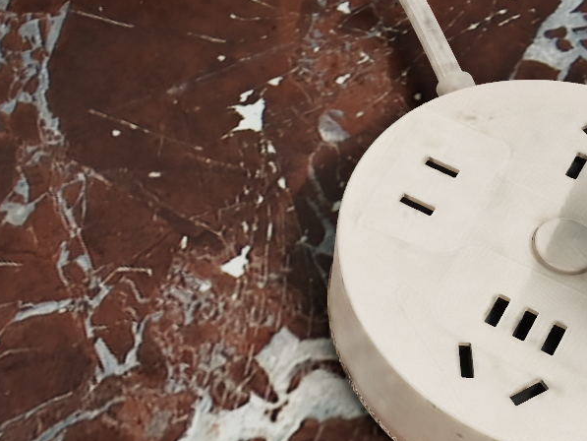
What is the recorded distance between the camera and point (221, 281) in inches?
10.50

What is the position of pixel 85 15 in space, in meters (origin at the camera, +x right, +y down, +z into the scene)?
(-0.063, -0.062, 0.321)

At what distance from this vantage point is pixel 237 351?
0.837 ft

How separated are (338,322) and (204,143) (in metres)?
0.074

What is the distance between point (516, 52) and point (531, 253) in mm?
96

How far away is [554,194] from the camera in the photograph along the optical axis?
0.248 metres

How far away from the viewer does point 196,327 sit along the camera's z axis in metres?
0.259

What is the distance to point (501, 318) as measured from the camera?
8.99 inches

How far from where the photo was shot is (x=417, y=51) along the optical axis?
31.5 centimetres

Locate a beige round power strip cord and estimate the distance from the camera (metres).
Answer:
(440, 44), 0.293 metres

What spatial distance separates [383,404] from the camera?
0.234m

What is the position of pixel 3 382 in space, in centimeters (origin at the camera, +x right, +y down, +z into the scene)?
(-6.8, 3.8, 24.8)

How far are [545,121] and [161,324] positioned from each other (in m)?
0.104

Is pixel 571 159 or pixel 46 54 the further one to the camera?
pixel 46 54

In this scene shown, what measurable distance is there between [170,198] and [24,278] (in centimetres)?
4.3

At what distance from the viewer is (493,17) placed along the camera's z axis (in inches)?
12.77
